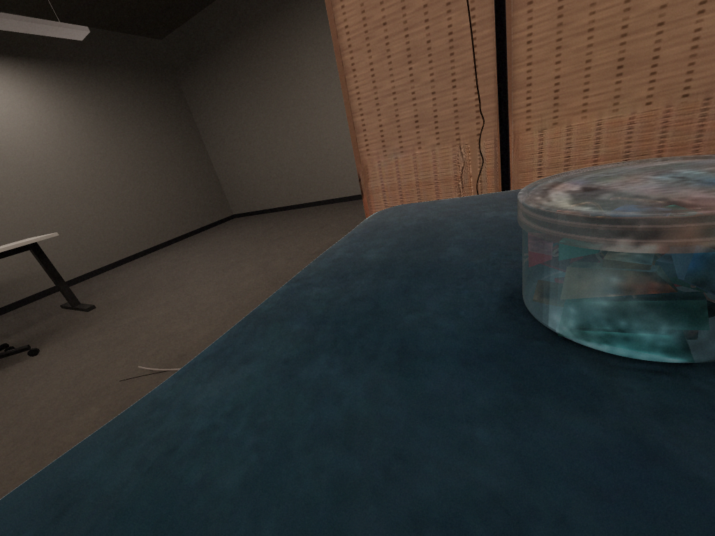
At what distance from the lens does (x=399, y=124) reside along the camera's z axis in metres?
0.849

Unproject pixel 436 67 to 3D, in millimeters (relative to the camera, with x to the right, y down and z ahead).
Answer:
(208, -528, 753)

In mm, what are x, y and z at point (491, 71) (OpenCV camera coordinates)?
(337, -492, 717)

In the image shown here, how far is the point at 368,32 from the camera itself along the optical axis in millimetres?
773

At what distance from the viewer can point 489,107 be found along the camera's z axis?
752 mm

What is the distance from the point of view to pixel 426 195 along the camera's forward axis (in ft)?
3.013

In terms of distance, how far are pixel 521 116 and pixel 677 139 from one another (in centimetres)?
32.9

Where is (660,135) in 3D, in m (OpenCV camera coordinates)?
(0.694, -0.303, 0.655)

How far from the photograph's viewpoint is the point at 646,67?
0.617 meters

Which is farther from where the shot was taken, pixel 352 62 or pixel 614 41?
pixel 352 62

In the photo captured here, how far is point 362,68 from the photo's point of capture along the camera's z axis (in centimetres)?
81.7

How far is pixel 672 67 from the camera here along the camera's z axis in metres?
0.603

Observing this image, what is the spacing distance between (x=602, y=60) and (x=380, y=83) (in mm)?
516

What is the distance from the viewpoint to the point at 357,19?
30.22 inches

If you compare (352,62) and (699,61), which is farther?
(352,62)

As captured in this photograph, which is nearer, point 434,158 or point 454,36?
point 454,36

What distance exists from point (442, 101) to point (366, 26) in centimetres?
28.4

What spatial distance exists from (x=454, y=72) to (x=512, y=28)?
14.3 cm

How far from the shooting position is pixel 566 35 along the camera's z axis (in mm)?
640

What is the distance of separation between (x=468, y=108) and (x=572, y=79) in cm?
22.8

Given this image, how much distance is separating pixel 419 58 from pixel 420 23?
7.2 cm
